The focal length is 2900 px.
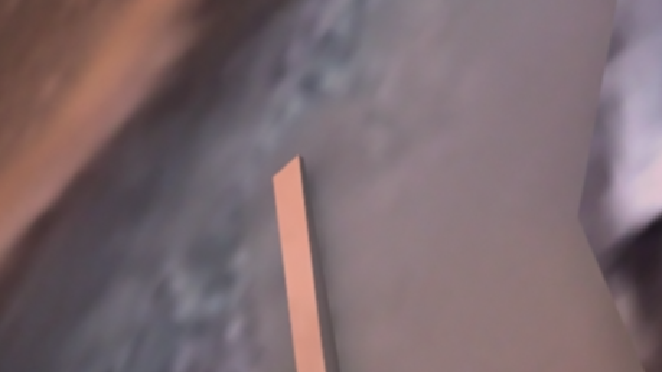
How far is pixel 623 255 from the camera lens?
33.1cm

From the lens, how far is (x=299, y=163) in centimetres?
41.6

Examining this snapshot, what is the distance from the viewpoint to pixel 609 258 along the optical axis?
0.33 meters

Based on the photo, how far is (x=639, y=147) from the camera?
0.34 m

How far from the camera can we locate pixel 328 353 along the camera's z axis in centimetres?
38.8

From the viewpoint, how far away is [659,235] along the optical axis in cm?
32.8

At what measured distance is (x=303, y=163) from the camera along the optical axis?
16.41 inches

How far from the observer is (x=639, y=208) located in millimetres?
333
